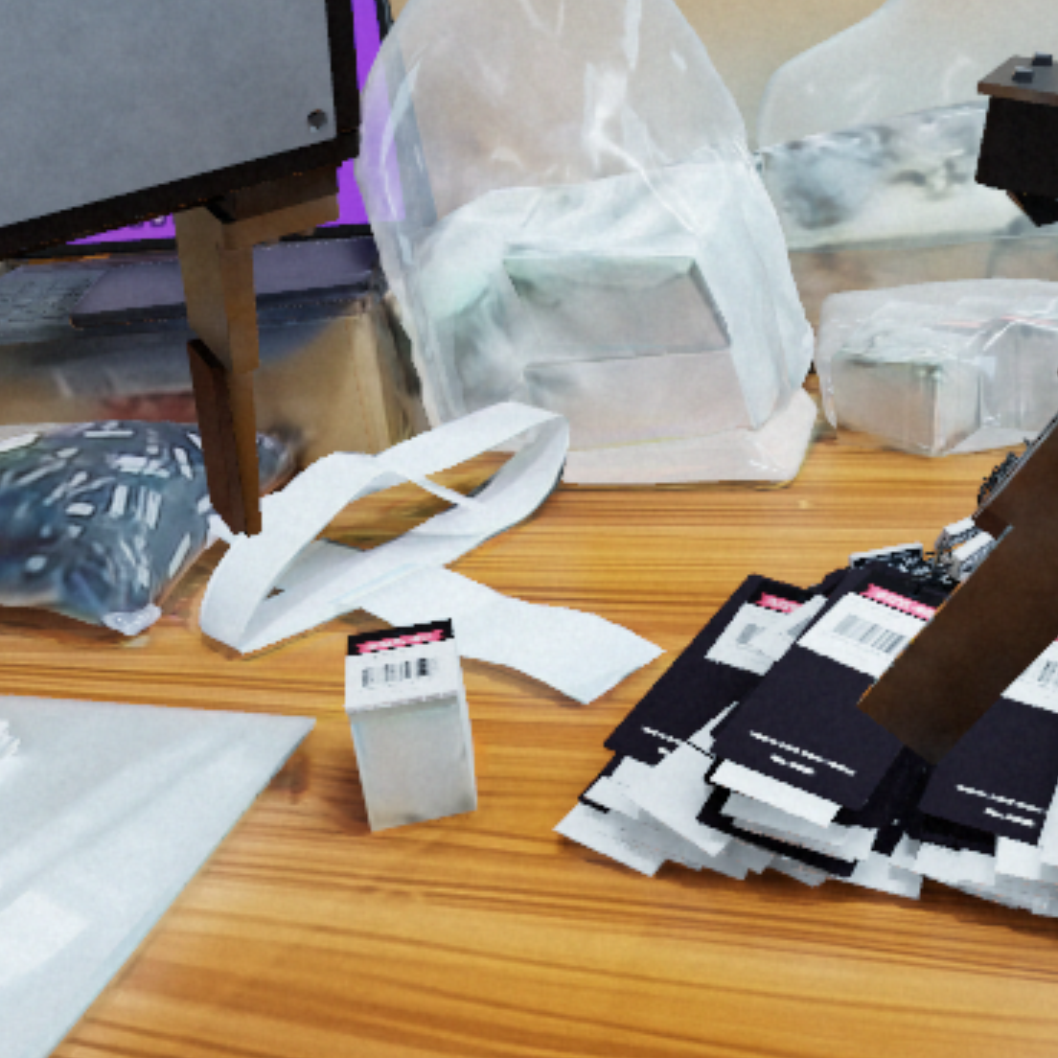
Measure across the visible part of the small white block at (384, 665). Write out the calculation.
Physical size ≈ 3.8 cm
Edges: (345, 672), (453, 654)
Apparent size = √((453 − 345)² + (672 − 654)²) = 109 px
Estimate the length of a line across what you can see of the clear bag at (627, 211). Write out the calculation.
Physical size ≈ 18.9 cm
Edges: (391, 284), (758, 172)
Apparent size = √((758 − 391)² + (284 − 172)²) = 384 px
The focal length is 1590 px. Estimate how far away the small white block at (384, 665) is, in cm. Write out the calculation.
Distance = focal length × physical size ÷ apparent size = 1590 × 3.8 ÷ 109 = 55.4 cm
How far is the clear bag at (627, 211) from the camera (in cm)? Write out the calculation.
Distance = focal length × physical size ÷ apparent size = 1590 × 18.9 ÷ 384 = 78.3 cm
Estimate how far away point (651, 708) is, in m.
0.548
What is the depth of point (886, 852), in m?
0.475
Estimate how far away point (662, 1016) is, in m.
0.437
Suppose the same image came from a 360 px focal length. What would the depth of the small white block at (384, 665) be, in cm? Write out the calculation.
Distance = focal length × physical size ÷ apparent size = 360 × 3.8 ÷ 109 = 12.6 cm
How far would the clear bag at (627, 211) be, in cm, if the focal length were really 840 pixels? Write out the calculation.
Distance = focal length × physical size ÷ apparent size = 840 × 18.9 ÷ 384 = 41.3 cm
